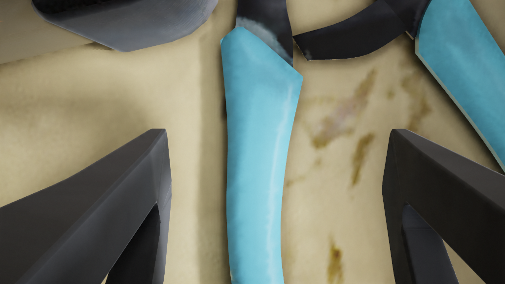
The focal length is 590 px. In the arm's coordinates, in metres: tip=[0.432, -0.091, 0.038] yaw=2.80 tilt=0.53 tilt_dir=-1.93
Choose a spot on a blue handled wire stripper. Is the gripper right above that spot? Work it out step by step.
Blue handled wire stripper: pixel (454, 37)
Going straight down, the gripper lands at: (269, 144)
Gap right in the picture: about 0.046 m
Gap up in the picture: about 0.026 m
Picture right, in the arm's axes = (cos(yaw), sin(yaw)) = (cos(2.80), sin(2.80)) = (-0.942, 0.335)
Picture up, in the arm's axes = (-sin(yaw), cos(yaw)) = (-0.335, -0.942)
Move = gap right * picture right + gap up * picture up = 0.046 * (-0.942, 0.335) + 0.026 * (-0.335, -0.942) = (-0.052, -0.009) m
Target = tip + move = (0.432, -0.091) + (-0.052, -0.009) = (0.380, -0.100) m
Distance to move = sqrt((-0.052)^2 + (-0.009)^2) = 0.053 m
Lined up (within 0.02 m)? 0.053 >= 0.02, so no
